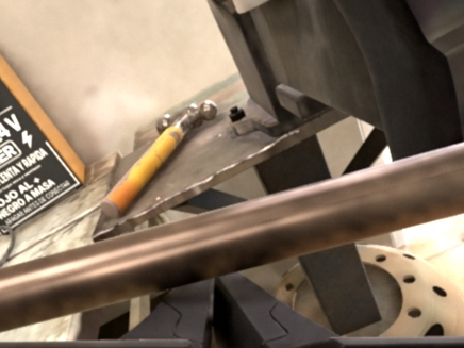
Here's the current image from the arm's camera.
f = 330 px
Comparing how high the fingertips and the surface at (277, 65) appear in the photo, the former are lower.
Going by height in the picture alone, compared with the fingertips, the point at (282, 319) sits lower.
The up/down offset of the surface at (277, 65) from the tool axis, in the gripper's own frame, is 8.1 centimeters up.
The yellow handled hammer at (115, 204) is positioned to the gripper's left.
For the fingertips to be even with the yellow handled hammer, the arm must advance 23.2 centimeters.
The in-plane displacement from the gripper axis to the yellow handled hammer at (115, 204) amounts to 8.0 centimeters left and 4.5 centimeters down.
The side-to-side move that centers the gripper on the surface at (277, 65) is 6.3 centimeters right.
